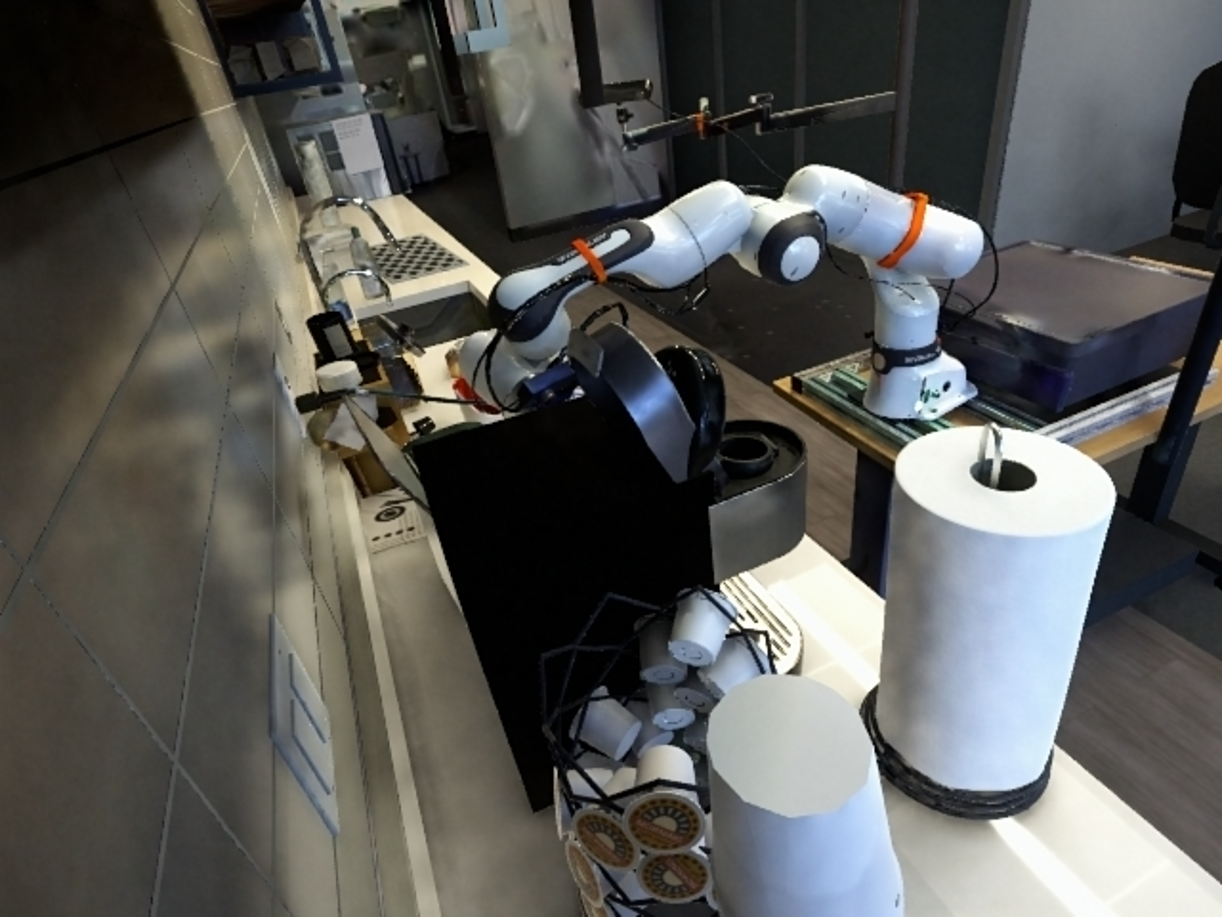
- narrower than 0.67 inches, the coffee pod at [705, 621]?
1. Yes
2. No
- 2.
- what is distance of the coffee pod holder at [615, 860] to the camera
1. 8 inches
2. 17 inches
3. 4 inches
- 2.
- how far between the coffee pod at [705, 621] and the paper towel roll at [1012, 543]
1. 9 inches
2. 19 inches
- 1.
